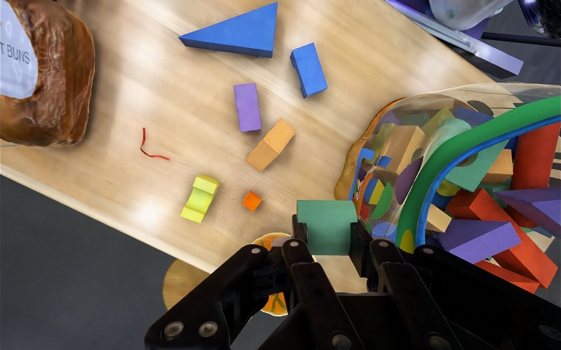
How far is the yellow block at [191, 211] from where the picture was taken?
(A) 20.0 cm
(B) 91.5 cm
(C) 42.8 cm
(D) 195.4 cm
(C) 42.8 cm

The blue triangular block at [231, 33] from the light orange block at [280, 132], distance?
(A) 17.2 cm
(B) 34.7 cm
(A) 17.2 cm

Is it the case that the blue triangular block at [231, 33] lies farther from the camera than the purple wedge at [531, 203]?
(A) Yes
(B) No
(A) Yes

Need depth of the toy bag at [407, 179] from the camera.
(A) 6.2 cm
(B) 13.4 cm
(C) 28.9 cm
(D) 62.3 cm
(C) 28.9 cm

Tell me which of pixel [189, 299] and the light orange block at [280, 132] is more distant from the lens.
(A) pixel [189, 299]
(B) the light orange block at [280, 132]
(B) the light orange block at [280, 132]

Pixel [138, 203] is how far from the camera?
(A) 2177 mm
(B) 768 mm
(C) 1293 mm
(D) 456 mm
(D) 456 mm

